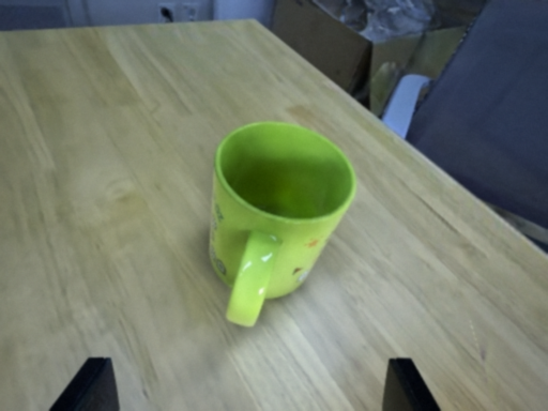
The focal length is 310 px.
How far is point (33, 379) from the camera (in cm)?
17.4
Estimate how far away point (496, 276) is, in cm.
28.8
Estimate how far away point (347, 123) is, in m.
0.41
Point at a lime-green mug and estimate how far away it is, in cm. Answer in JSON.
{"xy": [272, 204], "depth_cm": 27.2}
